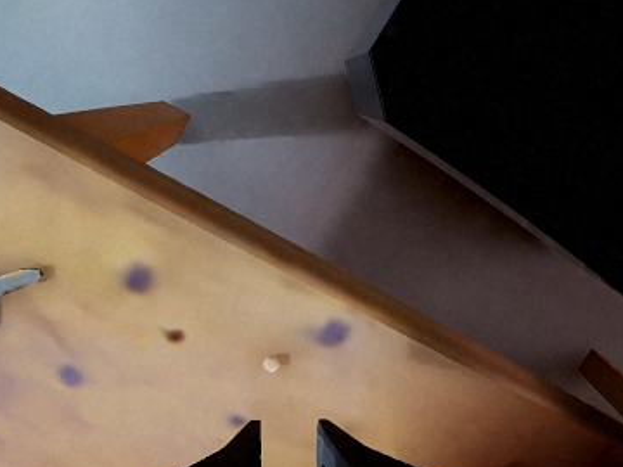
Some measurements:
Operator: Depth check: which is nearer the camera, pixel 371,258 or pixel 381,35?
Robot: pixel 381,35
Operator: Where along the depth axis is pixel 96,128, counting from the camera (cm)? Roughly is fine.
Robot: 42
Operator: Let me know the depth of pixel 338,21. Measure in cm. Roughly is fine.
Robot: 85
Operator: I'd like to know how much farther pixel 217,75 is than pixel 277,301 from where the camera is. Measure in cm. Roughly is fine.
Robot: 66
